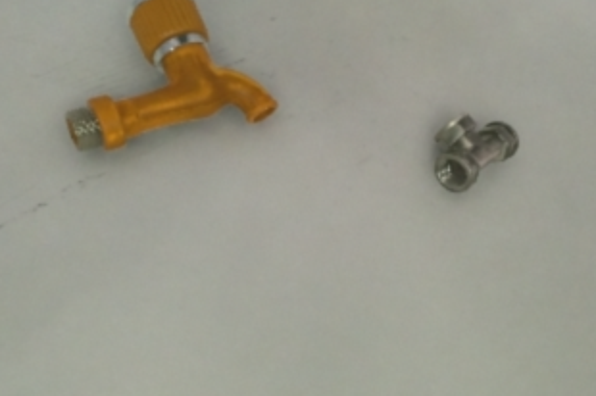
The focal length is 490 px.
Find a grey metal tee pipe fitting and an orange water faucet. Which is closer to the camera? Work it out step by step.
Grey metal tee pipe fitting: pixel (460, 135), depth ≈ 30.1 cm
Orange water faucet: pixel (170, 16), depth ≈ 25.3 cm
Depths: 25.3 < 30.1
Answer: orange water faucet
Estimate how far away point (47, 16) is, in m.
0.28
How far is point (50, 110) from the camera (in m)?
0.25
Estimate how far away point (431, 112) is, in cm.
33.2
